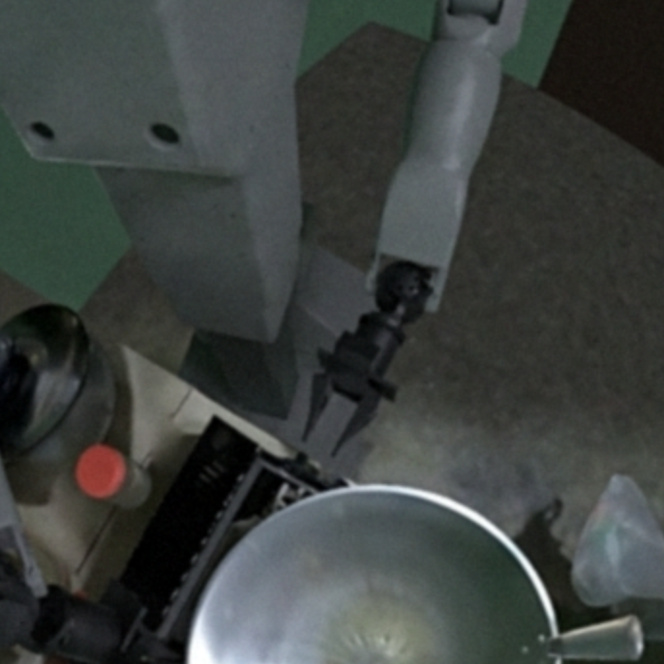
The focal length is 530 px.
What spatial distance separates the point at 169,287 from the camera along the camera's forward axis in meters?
0.749

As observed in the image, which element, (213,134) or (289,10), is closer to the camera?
(213,134)

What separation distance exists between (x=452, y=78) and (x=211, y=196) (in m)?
0.297

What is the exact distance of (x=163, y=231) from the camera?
24.27 inches

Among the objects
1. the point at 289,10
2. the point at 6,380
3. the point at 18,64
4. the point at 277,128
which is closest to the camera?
the point at 18,64

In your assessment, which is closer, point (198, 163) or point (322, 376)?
point (198, 163)

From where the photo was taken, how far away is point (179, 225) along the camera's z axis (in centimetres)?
59.9

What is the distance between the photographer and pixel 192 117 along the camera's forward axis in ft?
1.177

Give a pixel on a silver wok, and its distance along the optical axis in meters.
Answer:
(361, 637), 0.461 meters

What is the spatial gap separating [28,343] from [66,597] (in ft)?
1.395

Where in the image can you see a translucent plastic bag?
[639,570]

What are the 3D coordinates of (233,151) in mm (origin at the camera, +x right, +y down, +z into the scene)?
(-84, -159, 445)

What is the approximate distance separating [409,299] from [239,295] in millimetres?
239

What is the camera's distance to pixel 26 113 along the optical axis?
370 millimetres

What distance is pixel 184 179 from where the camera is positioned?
0.519 meters

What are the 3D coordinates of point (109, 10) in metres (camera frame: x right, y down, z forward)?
(-0.135, -0.207, 0.276)

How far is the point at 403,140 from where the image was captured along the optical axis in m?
0.616

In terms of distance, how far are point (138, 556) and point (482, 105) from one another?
620 millimetres

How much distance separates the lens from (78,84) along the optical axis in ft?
1.107
